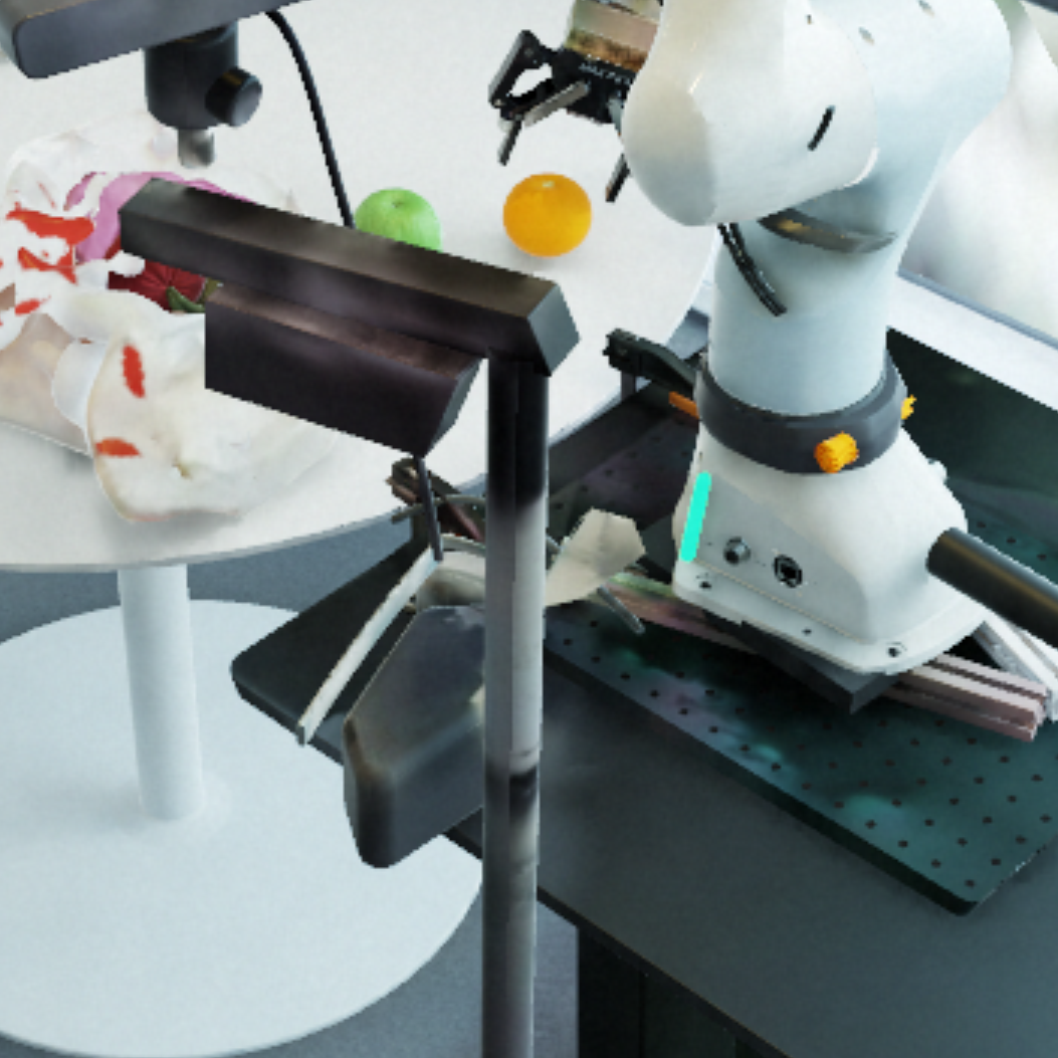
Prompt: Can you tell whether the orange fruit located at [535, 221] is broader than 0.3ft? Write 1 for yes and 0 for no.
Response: 0

